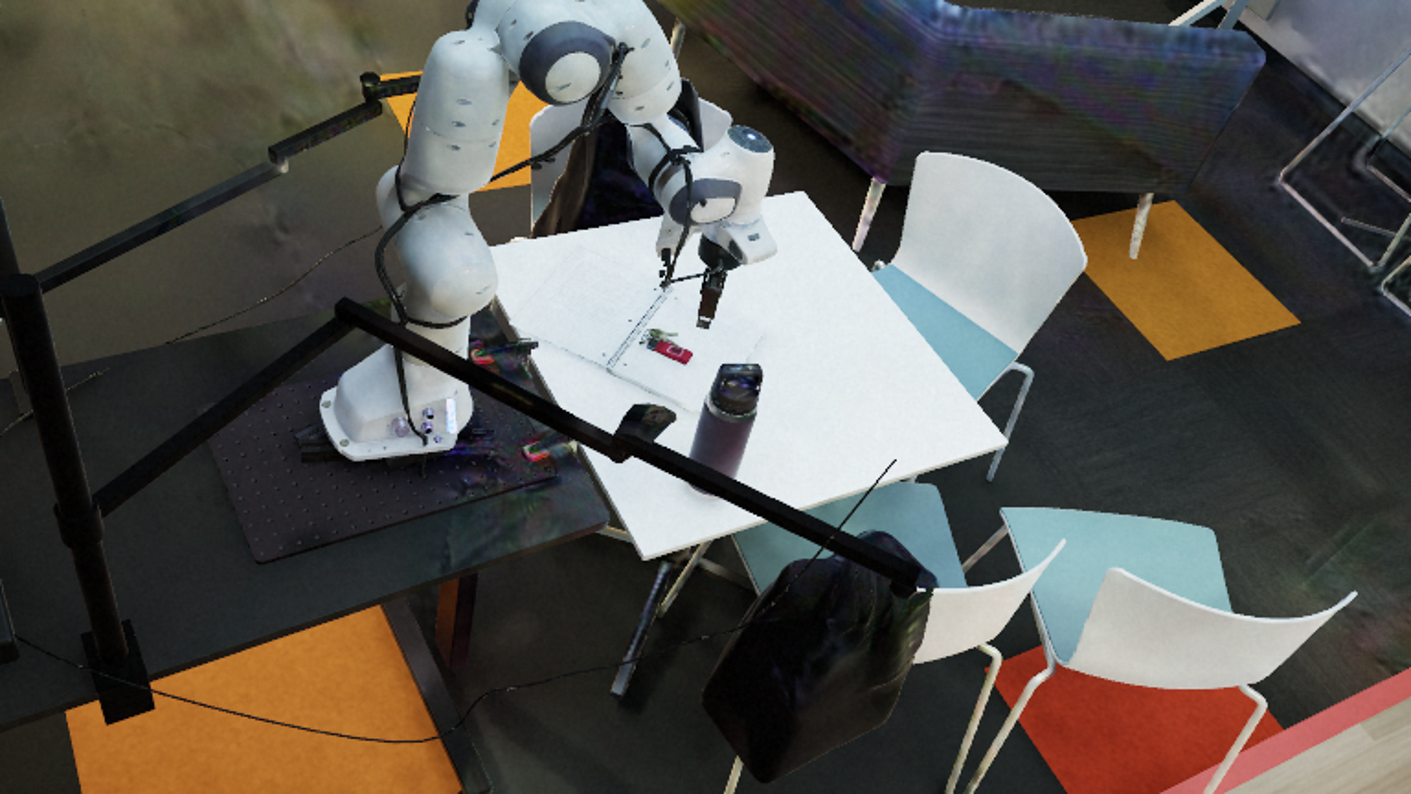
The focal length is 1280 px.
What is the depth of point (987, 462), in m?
3.371
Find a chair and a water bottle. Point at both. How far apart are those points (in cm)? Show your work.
Chair: at (1152, 589), depth ≈ 210.6 cm
Water bottle: at (715, 434), depth ≈ 200.3 cm
Gap in the image plane ≈ 76.5 cm
Depth gap = 210.6 - 200.3 = 10.3 cm
Total distance = √(gap in the image plane² + depth gap²) = √(76.5² + 10.3²) = 77.2 cm
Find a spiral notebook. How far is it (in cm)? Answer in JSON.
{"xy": [586, 302], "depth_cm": 238.7}
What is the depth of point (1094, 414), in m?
3.589
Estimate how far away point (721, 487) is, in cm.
154.5
